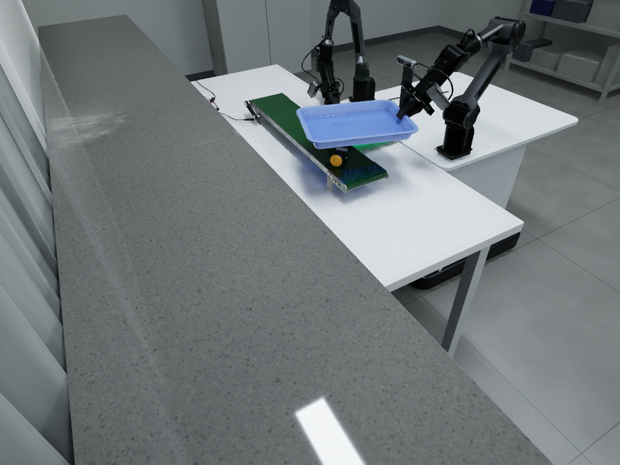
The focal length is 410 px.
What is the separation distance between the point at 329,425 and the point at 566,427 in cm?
124.8

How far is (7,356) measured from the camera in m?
0.60

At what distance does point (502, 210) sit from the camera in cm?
117.9

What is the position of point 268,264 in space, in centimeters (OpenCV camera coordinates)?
(-9.1, 7.1, 90.3)

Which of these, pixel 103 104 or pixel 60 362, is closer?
pixel 60 362

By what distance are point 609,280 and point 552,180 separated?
0.88 m

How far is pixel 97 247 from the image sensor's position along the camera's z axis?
38.14 inches

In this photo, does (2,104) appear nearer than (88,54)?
Yes

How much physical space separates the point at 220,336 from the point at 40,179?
80.3 cm

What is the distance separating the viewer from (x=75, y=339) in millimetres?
767

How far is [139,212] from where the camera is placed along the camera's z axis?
3.516ft

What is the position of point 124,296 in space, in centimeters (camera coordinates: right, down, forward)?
(-38.2, 13.3, 84.5)

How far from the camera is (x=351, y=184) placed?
1.19 metres

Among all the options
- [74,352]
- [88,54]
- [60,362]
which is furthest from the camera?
[88,54]

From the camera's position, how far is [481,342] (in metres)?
1.71

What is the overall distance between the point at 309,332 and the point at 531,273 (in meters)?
1.65

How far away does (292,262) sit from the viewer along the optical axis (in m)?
0.91
